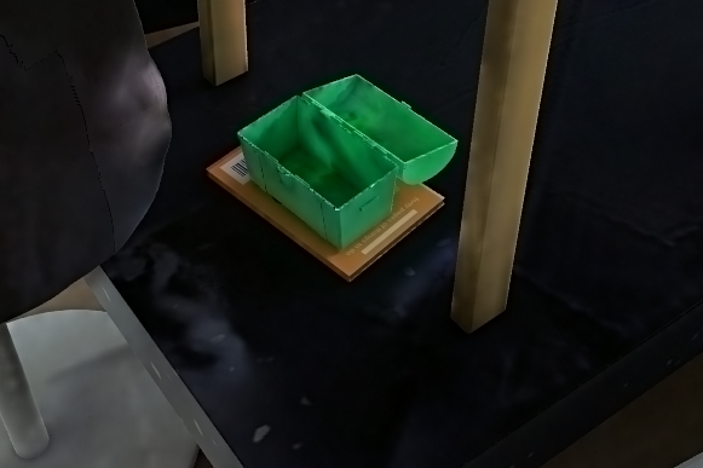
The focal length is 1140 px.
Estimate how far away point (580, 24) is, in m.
1.269
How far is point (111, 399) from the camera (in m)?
1.375
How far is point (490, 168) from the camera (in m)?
0.836
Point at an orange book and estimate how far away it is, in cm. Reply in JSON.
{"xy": [226, 171], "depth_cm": 110.4}
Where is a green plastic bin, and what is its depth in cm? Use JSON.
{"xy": [291, 156], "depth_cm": 111.1}
